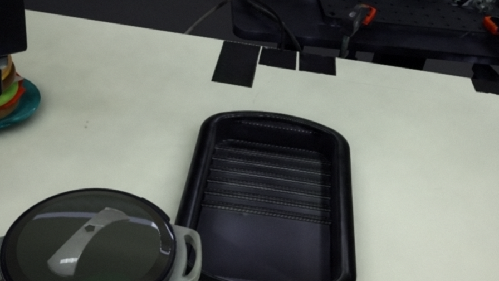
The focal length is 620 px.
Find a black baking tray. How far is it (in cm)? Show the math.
Location: (271, 213)
Edge pixels: (176, 214), (353, 205)
Apparent size = sqrt((353 - 176)**2 + (214 - 205)**2) = 177 px
Real size ~ 15.8 cm
Distance from the camera = focal length * real size / apparent size = 620 * 15.8 / 177 = 55.3 cm
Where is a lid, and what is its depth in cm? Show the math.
Location: (84, 231)
Edge pixels: (1, 273), (170, 231)
Apparent size = sqrt((170 - 1)**2 + (273 - 231)**2) = 174 px
Real size ~ 11.0 cm
Distance from the camera = focal length * real size / apparent size = 620 * 11.0 / 174 = 39.2 cm
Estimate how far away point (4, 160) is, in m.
0.594
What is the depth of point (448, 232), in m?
0.605
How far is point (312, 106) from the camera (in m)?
0.742
